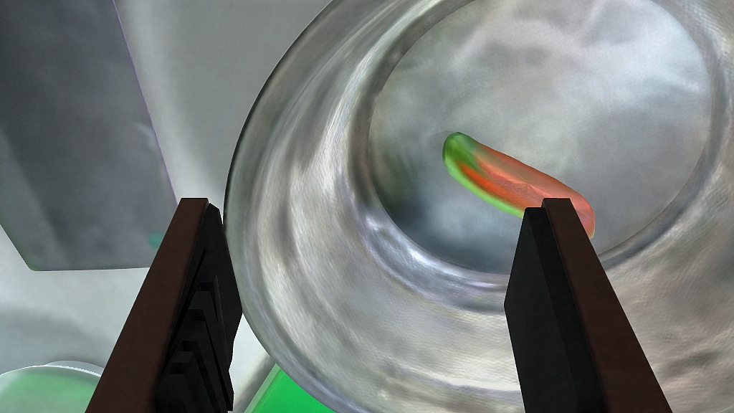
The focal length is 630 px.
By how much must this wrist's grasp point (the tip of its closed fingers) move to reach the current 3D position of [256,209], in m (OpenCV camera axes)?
(-0.034, -0.008, 0.074)

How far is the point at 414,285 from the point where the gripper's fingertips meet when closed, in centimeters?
16.9

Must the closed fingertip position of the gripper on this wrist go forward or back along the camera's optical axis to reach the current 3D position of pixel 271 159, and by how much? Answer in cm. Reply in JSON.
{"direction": "forward", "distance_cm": 6.6}

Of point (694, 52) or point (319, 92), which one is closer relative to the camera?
point (319, 92)

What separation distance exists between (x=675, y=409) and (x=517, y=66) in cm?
14.7

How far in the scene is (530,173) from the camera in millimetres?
251

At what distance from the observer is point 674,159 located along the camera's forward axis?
0.250 meters

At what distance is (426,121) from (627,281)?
0.383 ft

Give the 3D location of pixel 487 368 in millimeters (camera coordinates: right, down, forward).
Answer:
(52, 69, 271)

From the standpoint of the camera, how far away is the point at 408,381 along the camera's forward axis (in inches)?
10.11

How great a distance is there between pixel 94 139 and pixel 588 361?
0.791 ft

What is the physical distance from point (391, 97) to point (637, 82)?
0.090m

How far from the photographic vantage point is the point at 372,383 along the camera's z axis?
0.247 meters

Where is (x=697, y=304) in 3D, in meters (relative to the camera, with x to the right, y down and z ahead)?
(0.133, 0.039, 0.256)

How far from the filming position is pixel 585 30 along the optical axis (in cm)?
21.9

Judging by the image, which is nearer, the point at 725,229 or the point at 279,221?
the point at 279,221

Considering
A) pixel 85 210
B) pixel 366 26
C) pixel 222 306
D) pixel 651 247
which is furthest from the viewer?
pixel 85 210

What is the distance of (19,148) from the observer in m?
0.272

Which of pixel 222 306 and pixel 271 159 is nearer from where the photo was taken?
pixel 222 306

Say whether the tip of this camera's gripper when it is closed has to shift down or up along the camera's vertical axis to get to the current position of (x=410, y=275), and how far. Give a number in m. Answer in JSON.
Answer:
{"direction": "down", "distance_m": 0.021}

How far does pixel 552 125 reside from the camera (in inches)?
9.52

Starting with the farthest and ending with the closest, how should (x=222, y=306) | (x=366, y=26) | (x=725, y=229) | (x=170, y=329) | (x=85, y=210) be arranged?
1. (x=85, y=210)
2. (x=725, y=229)
3. (x=366, y=26)
4. (x=222, y=306)
5. (x=170, y=329)

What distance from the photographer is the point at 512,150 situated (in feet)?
0.816

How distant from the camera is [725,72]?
226 millimetres

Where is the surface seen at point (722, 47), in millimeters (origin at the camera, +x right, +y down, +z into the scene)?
(123, -55, 220)

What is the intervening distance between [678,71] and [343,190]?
0.427 feet
